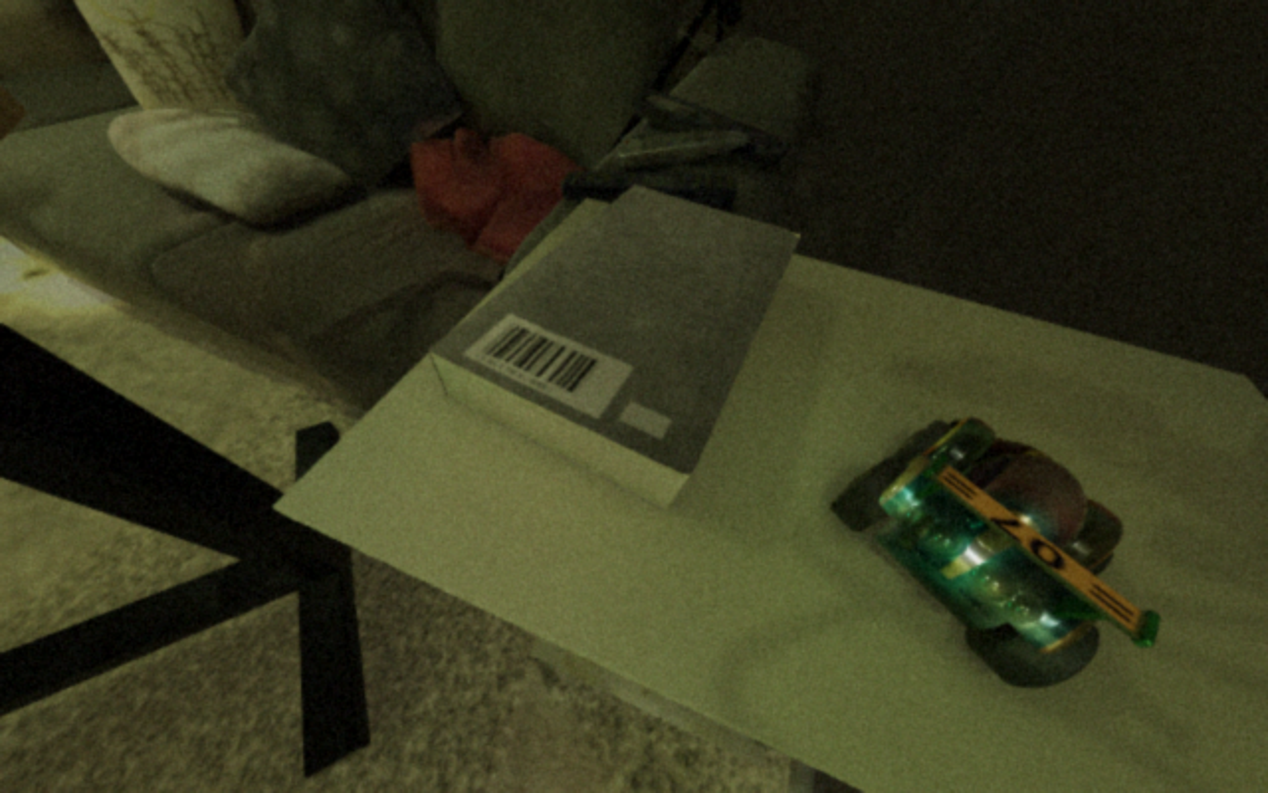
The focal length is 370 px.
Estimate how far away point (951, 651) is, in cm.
12.0
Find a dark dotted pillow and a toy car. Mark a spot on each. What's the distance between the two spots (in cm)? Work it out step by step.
Dark dotted pillow: pixel (345, 68), depth ≈ 84.1 cm
Toy car: pixel (1007, 500), depth ≈ 10.6 cm
Gap in the image plane ≈ 107.7 cm
Depth gap = 84.1 - 10.6 = 73.5 cm
Distance = √(gap in the image plane² + depth gap²) = √(107.7² + 73.5²) = 130.4 cm
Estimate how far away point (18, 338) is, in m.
0.32
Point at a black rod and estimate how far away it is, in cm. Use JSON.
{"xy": [730, 6], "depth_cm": 87.8}
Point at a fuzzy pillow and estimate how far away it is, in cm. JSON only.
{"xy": [212, 173], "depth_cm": 80.3}
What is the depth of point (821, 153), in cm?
112.7
